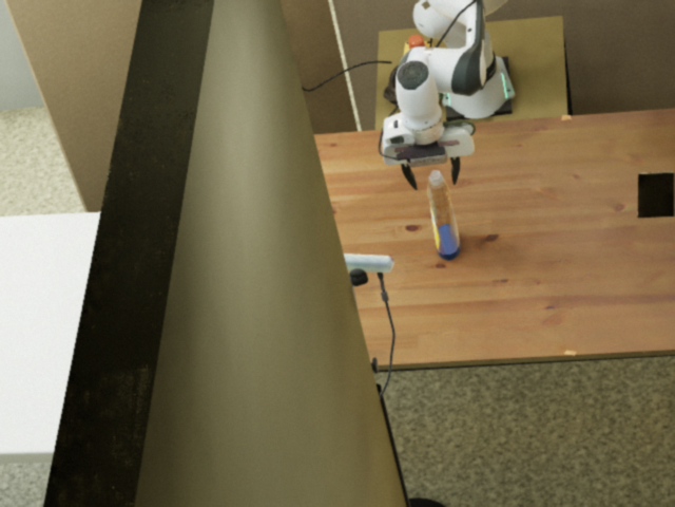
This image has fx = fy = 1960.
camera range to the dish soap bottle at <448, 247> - 4.45 m
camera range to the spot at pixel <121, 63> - 5.04 m
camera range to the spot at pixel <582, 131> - 4.69 m
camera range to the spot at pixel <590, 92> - 5.63 m
